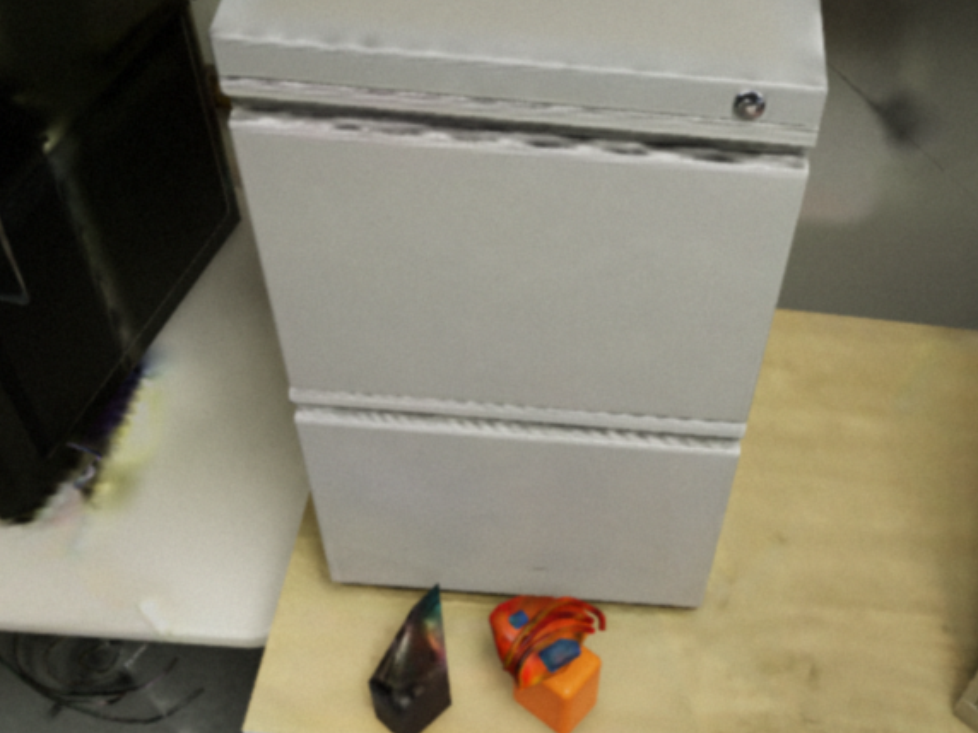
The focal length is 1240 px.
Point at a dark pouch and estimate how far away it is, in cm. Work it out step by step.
Pixel: (418, 656)
Edges: (376, 669), (447, 661)
Apparent size = sqrt((447 - 376)^2 + (669 - 661)^2) = 71 px
Actual size: about 6.7 cm
Depth = focal length * actual size / apparent size = 1240 * 6.7 / 71 = 117.0 cm
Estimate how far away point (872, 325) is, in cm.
159.4
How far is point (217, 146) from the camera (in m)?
1.738
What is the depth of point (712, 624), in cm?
132.3
